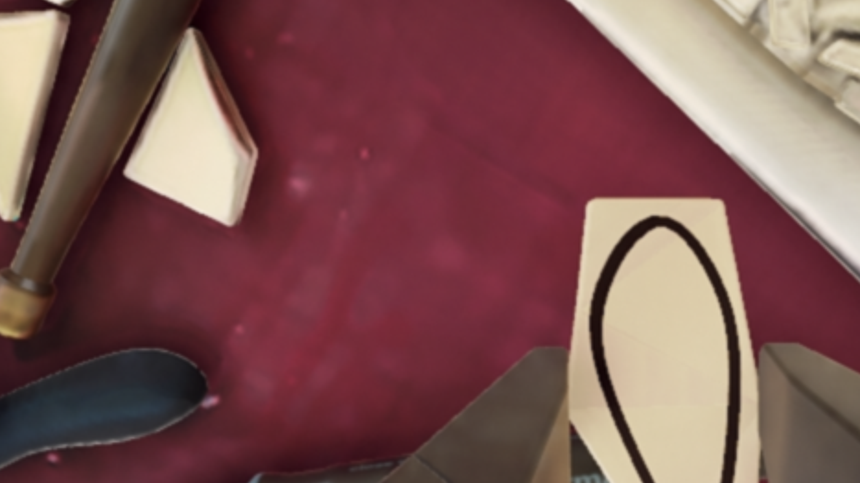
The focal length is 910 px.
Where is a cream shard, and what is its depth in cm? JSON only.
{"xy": [196, 100], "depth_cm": 17.1}
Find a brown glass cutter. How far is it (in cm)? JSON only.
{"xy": [76, 176], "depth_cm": 16.6}
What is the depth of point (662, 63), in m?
0.151
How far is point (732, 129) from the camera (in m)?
0.151
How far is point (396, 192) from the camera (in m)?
0.176
